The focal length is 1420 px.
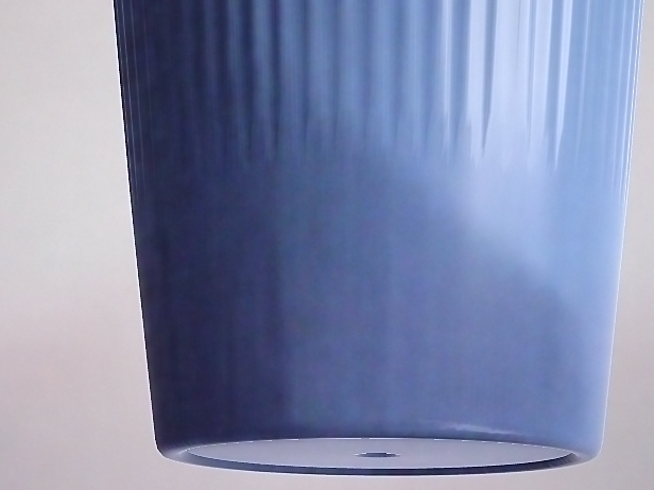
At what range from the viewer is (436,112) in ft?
0.513

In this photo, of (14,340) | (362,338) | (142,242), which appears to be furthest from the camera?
(14,340)

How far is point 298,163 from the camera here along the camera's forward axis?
15.7 centimetres

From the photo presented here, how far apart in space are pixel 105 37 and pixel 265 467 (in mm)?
558

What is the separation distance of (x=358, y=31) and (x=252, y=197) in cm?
2.2

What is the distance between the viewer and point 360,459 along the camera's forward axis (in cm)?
18.6

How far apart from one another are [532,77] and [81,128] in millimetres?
578

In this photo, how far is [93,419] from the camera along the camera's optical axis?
68.5cm

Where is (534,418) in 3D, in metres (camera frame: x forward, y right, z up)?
(0.158, 0.023, -0.019)

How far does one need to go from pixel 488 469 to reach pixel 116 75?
0.556 m

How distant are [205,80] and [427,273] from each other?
3.5 cm

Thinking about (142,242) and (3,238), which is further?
(3,238)

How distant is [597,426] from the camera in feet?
0.554

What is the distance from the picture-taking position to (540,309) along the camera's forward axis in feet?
0.523

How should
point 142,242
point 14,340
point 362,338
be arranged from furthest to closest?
point 14,340, point 142,242, point 362,338

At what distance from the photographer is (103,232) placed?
0.706m

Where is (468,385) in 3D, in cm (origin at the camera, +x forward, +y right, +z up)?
(15.4, 1.5, -1.5)

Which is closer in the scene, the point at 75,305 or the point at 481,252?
the point at 481,252

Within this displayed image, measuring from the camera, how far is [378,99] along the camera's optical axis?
15.6 centimetres

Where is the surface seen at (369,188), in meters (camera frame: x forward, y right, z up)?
(0.155, 0.005, 0.006)

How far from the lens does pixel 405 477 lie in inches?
26.72

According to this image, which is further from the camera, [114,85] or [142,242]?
[114,85]

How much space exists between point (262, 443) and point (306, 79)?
1.72 inches
